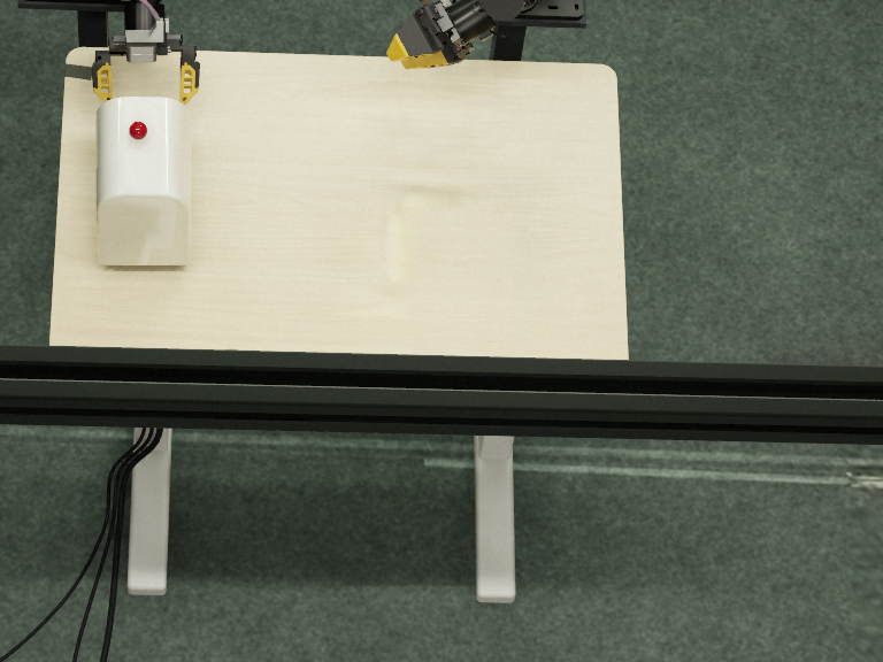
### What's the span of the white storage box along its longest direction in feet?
0.8

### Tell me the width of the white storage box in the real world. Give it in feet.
0.4

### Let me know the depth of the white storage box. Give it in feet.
14.2

